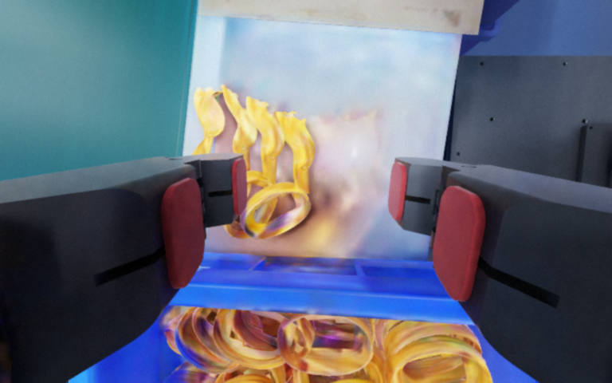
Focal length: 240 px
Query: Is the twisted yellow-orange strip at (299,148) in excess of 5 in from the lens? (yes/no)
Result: yes
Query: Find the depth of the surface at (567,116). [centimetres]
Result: 60.3 cm
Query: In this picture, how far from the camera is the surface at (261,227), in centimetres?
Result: 30.5 cm
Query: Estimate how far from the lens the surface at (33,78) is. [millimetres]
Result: 358 mm
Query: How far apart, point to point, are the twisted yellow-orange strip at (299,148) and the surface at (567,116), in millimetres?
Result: 752 mm
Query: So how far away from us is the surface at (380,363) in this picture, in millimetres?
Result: 253 mm
